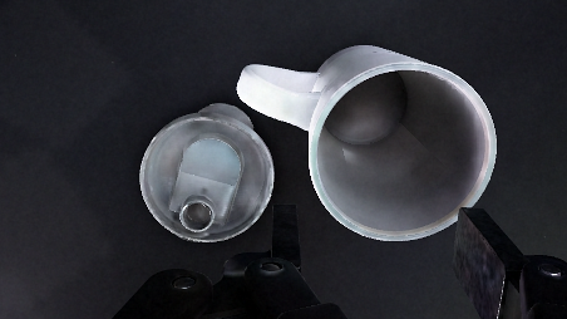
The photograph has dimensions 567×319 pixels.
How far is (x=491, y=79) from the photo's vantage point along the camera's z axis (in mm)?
373

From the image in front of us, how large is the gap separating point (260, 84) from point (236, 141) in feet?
0.377

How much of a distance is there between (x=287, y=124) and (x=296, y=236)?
238 millimetres

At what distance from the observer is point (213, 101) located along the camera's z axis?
374mm

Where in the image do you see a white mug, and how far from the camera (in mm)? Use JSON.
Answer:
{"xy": [370, 106], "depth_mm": 374}

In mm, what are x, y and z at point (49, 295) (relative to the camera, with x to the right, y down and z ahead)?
(-170, 99, 417)

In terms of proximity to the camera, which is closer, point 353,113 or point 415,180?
point 415,180

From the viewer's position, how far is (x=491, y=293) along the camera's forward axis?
14.3 centimetres

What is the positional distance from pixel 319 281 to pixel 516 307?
29.5cm

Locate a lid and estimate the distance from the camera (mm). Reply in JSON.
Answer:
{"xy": [185, 189], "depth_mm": 382}

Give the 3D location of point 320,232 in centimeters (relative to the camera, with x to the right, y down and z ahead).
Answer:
(2.6, 5.2, 40.6)

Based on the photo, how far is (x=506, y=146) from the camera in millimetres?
388

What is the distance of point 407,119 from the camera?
366 mm

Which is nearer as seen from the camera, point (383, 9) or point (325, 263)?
point (383, 9)

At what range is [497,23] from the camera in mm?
362

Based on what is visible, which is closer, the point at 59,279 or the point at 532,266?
the point at 532,266

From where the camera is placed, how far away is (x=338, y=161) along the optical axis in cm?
33.2

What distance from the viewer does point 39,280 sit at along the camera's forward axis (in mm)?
413

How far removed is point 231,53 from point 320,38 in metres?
0.058
